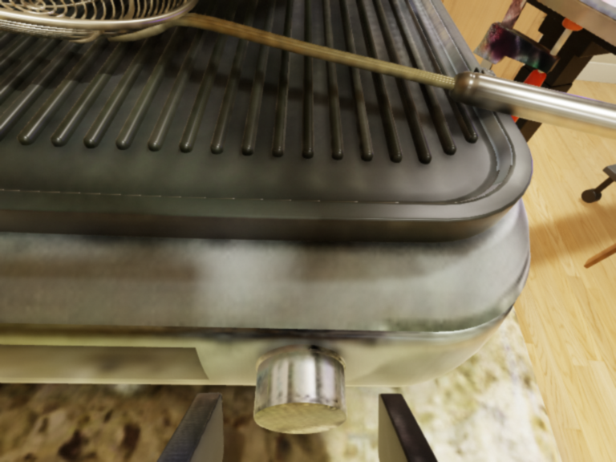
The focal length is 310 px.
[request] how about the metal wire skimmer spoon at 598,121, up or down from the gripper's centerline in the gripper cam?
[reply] up
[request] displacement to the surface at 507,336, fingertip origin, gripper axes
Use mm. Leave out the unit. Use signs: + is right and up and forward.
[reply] [106, 3, 62]
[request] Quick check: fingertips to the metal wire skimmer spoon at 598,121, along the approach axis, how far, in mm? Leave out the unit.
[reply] 21
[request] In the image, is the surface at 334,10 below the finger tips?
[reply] no
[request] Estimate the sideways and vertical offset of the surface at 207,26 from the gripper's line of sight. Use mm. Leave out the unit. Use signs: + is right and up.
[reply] [-39, 143]
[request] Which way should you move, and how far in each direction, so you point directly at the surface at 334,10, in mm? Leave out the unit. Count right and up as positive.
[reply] [18, 188]
